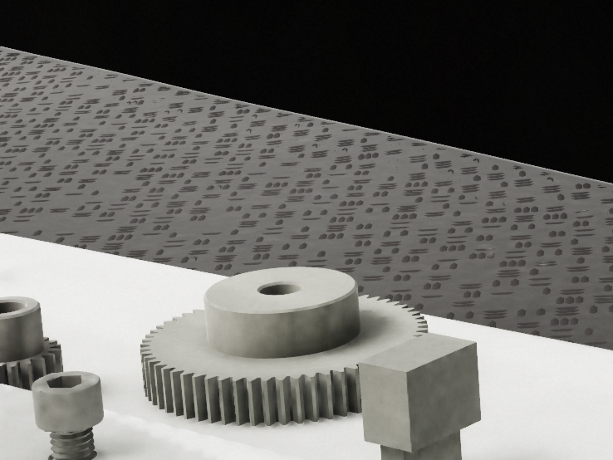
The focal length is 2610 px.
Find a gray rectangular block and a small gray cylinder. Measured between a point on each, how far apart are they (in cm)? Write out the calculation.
Gray rectangular block: at (423, 374), depth ≈ 49.0 cm
Small gray cylinder: at (72, 407), depth ≈ 48.3 cm
Gap across the image ≈ 6.5 cm
Depth gap = 49.0 - 48.3 = 0.7 cm
Total distance = sqrt(gap across the image^2 + depth gap^2) = sqrt(6.5^2 + 0.7^2) = 6.5 cm
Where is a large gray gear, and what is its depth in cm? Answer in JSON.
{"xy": [288, 322], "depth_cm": 55.1}
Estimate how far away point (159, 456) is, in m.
0.488
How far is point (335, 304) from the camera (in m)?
0.555
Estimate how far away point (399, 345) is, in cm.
50.2
